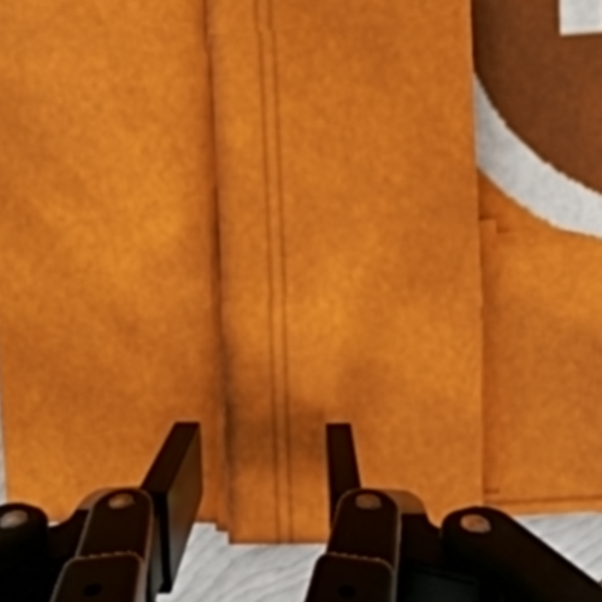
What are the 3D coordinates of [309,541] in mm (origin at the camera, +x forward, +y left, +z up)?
(176, -2, -68)

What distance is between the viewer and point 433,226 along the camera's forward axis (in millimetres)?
157

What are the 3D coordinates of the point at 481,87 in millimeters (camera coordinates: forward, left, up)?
(161, -53, 63)

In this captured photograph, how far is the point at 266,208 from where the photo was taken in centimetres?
15.6

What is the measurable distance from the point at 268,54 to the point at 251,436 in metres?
0.109

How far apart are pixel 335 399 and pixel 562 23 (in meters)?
0.126

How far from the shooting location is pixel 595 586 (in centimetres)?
9.3

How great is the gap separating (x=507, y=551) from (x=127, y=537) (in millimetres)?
64

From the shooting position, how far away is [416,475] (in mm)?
171

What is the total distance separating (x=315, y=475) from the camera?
0.171 metres

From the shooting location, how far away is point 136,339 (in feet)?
0.557

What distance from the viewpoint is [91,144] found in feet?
0.518

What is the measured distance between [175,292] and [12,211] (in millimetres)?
54

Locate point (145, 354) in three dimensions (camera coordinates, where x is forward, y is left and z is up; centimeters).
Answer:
(17.1, 4.7, -1.5)

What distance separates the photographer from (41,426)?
6.93 inches

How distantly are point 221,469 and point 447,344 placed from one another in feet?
0.251

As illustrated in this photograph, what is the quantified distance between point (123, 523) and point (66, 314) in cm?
8.0

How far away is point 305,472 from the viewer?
17.1 centimetres
